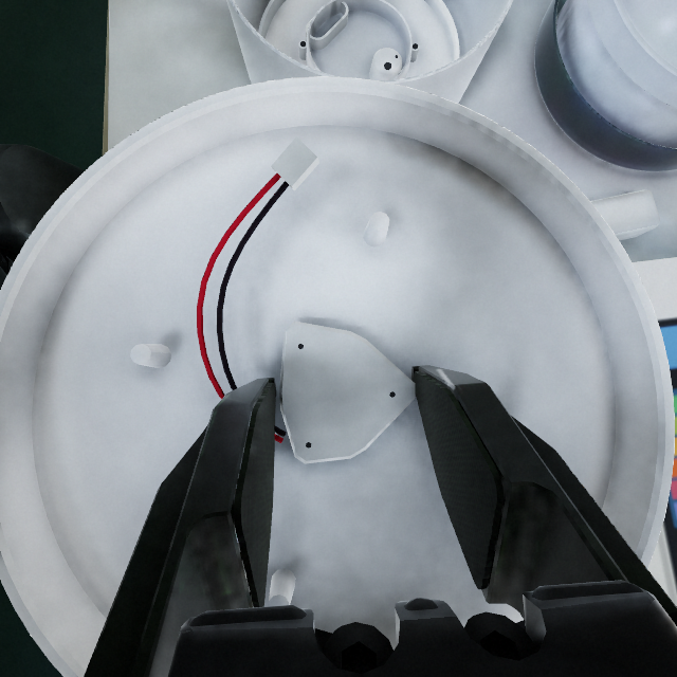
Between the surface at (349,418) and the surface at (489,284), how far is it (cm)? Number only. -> 5.6
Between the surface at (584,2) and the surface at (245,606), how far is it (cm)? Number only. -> 36.9
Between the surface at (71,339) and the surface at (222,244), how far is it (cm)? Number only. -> 5.7
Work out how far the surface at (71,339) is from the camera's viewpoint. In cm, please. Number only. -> 11.0
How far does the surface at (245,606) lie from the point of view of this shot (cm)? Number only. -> 6.5
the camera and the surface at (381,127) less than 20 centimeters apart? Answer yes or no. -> yes
